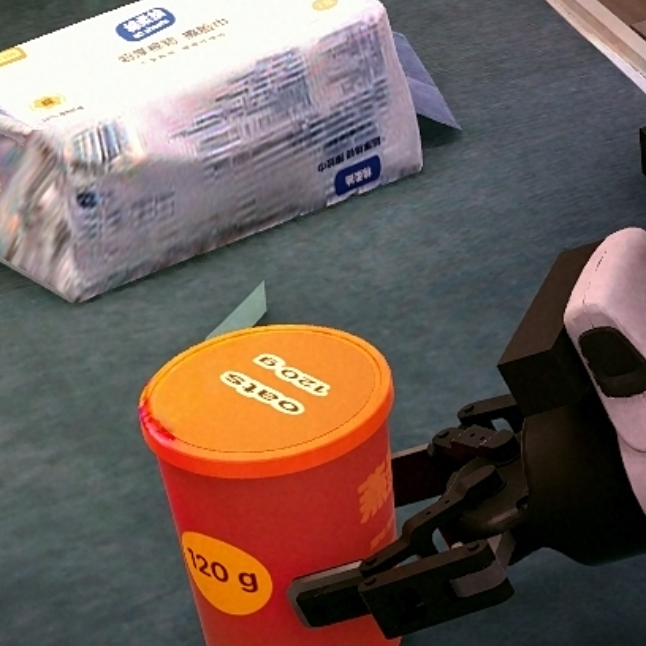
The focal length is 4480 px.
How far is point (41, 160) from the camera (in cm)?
218.5
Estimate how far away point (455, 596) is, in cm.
179.3
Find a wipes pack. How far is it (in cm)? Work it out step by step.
Pixel: (163, 98)
Edges: (142, 0), (235, 240)
Size in the image = sqrt((235 - 142)^2 + (240 - 0)^2) = 257 px
True size ≈ 13.5 cm
Distance = focal length * true size / size in the image = 4480 * 13.5 / 257 = 235.3 cm
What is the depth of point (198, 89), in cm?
220.4
